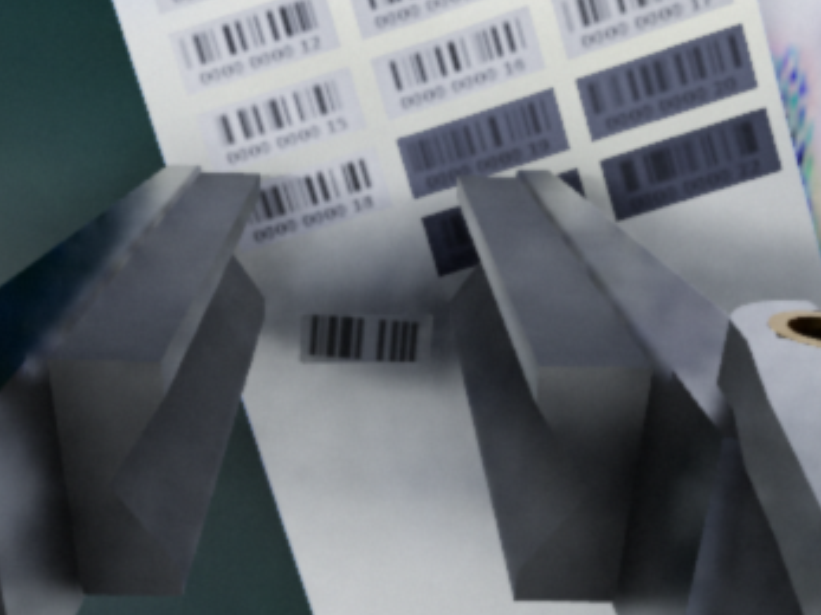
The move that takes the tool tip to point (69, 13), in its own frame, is 4 cm left, 3 cm up and 2 cm forward.
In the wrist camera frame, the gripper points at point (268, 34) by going up.
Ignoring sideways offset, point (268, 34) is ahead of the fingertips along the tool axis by 2 cm.
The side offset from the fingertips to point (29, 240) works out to 5 cm left.
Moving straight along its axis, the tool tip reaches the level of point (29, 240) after 1 cm.
